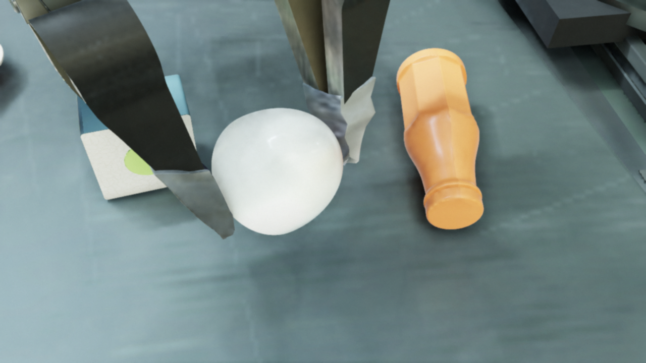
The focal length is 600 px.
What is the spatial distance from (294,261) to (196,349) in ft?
0.147

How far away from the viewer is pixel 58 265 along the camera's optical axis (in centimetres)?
20.7

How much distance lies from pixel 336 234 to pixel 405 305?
3.7 centimetres

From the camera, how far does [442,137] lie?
21.8 centimetres

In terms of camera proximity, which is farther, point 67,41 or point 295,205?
point 295,205

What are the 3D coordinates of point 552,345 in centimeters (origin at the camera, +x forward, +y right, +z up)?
(19.6, 7.6, -5.4)

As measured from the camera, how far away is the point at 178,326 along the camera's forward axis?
0.195 m

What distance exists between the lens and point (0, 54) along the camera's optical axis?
0.841 feet

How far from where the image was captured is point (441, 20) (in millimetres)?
307

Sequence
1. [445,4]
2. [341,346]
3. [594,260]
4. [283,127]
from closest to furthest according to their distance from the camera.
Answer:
[283,127]
[341,346]
[594,260]
[445,4]

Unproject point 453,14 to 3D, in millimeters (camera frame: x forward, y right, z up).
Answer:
(311, 68, 87)

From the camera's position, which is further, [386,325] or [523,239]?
[523,239]

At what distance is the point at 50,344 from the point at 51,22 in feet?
0.371

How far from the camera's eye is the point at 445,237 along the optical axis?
0.728 ft

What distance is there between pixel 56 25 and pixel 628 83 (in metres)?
0.249

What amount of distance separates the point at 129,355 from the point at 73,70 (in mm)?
103

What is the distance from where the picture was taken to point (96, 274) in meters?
0.205

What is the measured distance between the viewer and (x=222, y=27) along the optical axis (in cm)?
29.5

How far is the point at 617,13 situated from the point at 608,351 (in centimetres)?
15.0

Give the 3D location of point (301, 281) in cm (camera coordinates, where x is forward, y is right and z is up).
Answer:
(20.7, -0.7, -3.5)

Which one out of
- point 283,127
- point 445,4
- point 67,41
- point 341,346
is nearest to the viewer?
point 67,41

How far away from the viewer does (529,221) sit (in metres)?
0.228

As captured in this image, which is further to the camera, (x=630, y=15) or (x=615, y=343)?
(x=630, y=15)
